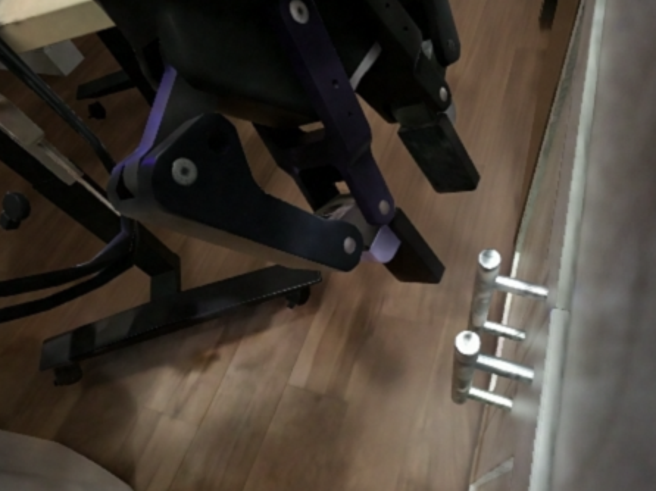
Q: Estimate how far from the lens the surface at (347, 422) is.
A: roughly 841 mm
Q: How far is the surface at (262, 93) from where the picture was taken?
A: roughly 104 mm
Q: depth from camera for the surface at (515, 269)
A: roughly 739 mm
Q: Find the distance between the surface at (472, 77) and the camera.
A: roughly 1311 mm
Q: Roughly how far is the surface at (611, 474) from the surface at (190, 56) in the actual scene?
A: roughly 127 mm
